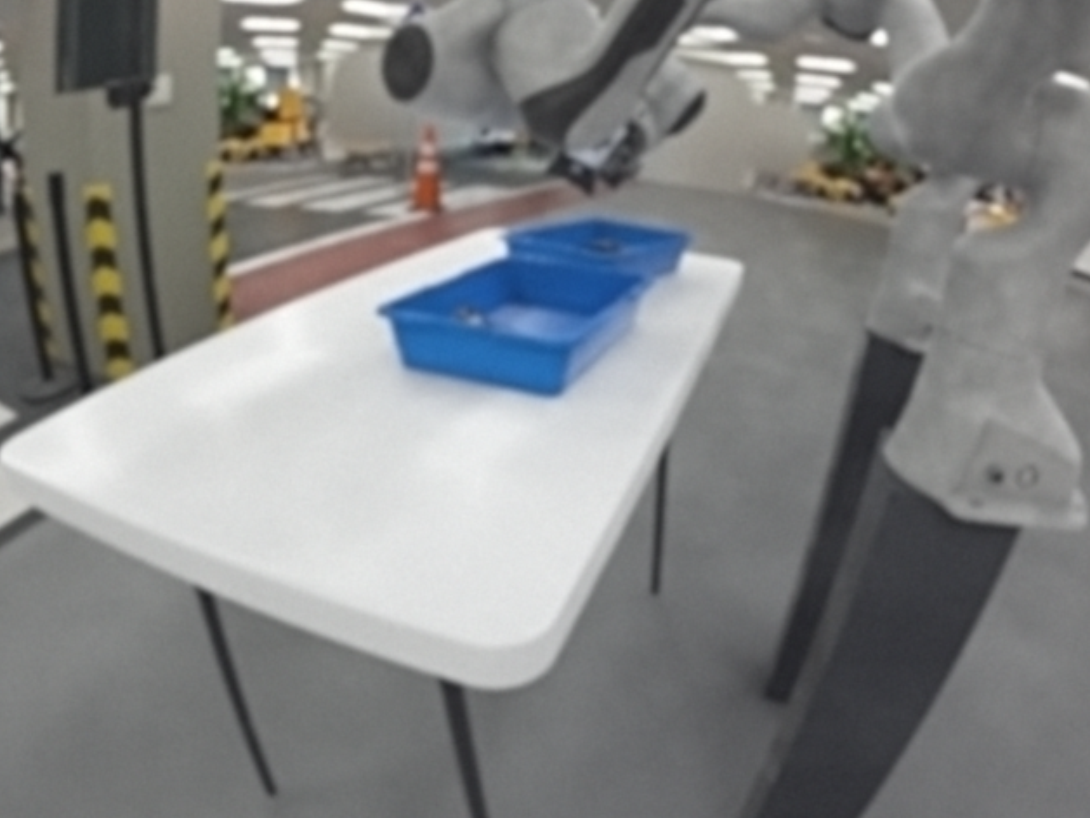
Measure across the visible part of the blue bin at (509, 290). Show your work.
Physical size: about 29.4 cm
Edges: (377, 305), (621, 339)
Size in the image = sqrt((621 - 377)^2 + (339 - 305)^2) = 246 px
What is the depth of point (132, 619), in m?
1.33
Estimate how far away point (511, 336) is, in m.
0.64
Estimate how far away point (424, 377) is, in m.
0.71
